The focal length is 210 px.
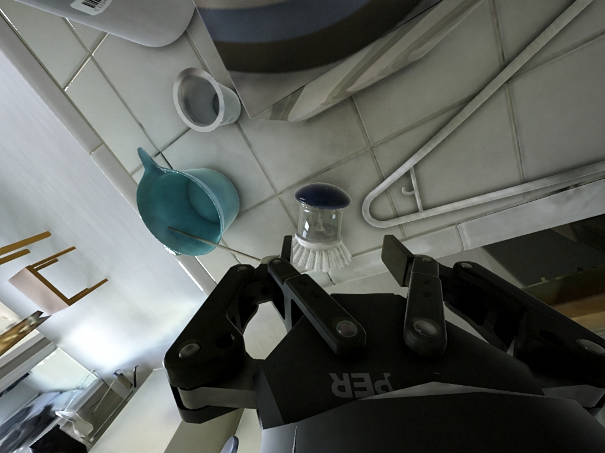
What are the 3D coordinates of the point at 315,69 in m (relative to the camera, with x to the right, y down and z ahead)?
(0.005, -0.061, 0.080)

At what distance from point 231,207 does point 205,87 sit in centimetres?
11.7

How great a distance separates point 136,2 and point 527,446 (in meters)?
0.26

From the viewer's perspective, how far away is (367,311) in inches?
3.27

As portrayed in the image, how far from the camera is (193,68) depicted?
0.16m

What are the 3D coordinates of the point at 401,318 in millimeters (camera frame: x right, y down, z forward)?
(38, 35, 79)

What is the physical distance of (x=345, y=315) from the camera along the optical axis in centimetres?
7.2

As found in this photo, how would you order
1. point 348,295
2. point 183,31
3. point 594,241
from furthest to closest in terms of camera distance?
point 594,241 → point 183,31 → point 348,295

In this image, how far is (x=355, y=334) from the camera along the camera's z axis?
0.213 feet

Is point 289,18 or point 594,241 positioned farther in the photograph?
point 594,241

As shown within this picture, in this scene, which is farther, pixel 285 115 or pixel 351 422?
pixel 285 115

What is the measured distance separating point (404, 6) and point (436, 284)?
0.10m

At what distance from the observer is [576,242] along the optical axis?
49.3cm

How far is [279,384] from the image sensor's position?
58 mm

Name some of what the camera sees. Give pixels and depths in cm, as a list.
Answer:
- wooden stick [256,259]: 19.7 cm
- small white cup [191,95]: 18.8 cm
- plastic clothes hanger [549,181]: 18.4 cm
- dish brush [313,231]: 20.0 cm
- blue container [163,193]: 23.7 cm

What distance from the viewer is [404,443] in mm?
29

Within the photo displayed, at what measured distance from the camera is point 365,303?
88mm

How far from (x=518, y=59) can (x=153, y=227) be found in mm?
359
